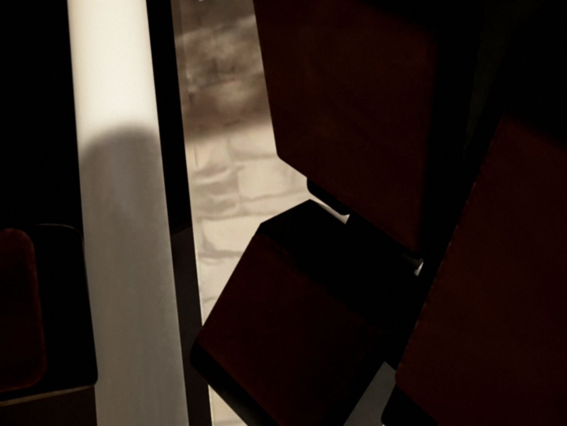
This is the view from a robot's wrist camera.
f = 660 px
Question: Is the spot at (400, 289) or the spot at (155, 112) the nearer one?
Answer: The spot at (400, 289)

Question: Can you tell me which is farther away, the spot at (280, 259) or the spot at (335, 99)?
Answer: The spot at (280, 259)

Question: From the camera's point of view, is the white tube at (126, 330) more than 5 cm away? (yes/no)
Answer: Yes

Question: What's the distance to the spot at (301, 323) from the camera position?
Answer: 8.5 cm

Question: Checking: how far is the spot at (155, 112) from the white tube at (126, 330)?
Answer: 3.7 cm

